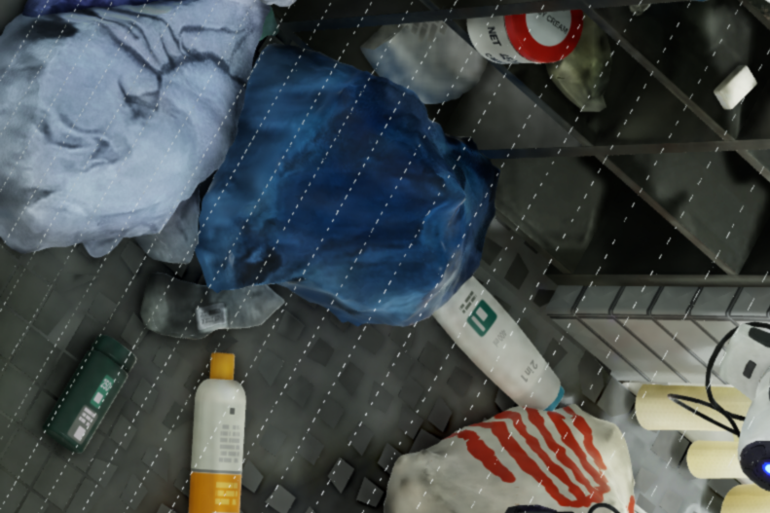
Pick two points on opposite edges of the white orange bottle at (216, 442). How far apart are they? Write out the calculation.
Physical span ≈ 5.7 cm
Edges: (192, 441), (243, 444)
Apparent span = √((243 − 192)² + (444 − 441)²) = 51 px
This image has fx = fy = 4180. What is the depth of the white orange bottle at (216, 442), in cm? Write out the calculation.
Depth = focal length × physical span / apparent span = 4180 × 5.7 / 51 = 467.2 cm
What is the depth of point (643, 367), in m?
5.086
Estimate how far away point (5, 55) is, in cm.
458.0
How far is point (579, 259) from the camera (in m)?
5.045
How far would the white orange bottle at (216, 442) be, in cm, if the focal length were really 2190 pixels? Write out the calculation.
Depth = focal length × physical span / apparent span = 2190 × 5.7 / 51 = 244.8 cm
